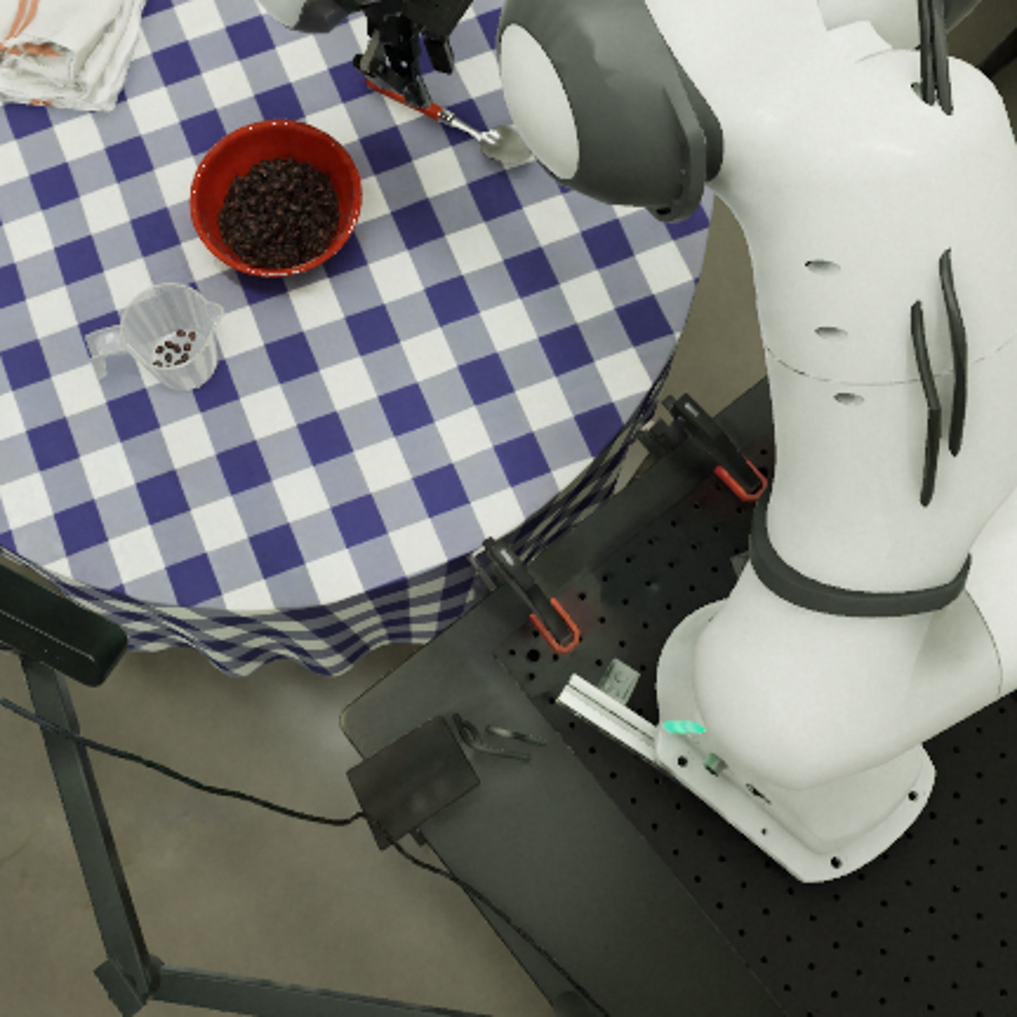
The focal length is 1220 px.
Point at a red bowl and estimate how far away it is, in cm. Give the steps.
Location: (250, 147)
Opposite edges: (188, 198), (362, 198)
Span in the image = 362 - 188 = 174 px
Physical span ≈ 16.5 cm
Distance from the camera = focal length * physical span / span in the image = 1220 * 16.5 / 174 = 115.7 cm
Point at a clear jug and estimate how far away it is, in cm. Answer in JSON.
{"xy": [170, 304], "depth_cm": 113.8}
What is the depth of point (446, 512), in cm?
112.8
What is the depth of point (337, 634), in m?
1.253
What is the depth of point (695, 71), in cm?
47.8
